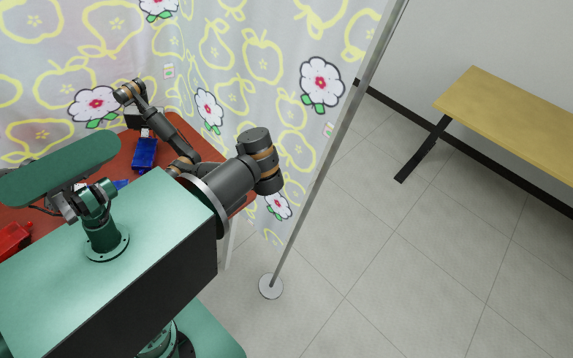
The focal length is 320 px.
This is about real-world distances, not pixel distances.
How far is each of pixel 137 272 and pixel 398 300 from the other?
1737 millimetres

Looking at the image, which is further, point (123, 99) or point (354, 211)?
point (354, 211)

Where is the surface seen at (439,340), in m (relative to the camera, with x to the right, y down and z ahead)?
(0.786, 0.823, 1.842)

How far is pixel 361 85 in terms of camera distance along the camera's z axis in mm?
743

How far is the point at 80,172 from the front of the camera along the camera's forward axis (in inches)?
16.22

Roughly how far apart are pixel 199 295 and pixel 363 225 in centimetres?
110.5

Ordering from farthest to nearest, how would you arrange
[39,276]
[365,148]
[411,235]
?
[365,148] → [411,235] → [39,276]

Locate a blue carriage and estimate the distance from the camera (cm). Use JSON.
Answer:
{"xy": [142, 147], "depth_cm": 119.6}

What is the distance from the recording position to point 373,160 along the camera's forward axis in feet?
8.39

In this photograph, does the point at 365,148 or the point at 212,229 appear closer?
the point at 212,229

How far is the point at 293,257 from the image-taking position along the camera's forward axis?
1.93 m

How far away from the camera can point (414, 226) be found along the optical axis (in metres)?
2.25

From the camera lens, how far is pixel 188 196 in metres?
0.60

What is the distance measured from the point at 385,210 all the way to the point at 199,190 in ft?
6.12

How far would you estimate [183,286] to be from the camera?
2.102 ft

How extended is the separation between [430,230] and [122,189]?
6.976 feet

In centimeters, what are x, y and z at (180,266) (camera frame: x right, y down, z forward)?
(-19.2, 15.3, 58.0)

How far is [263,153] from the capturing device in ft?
2.51
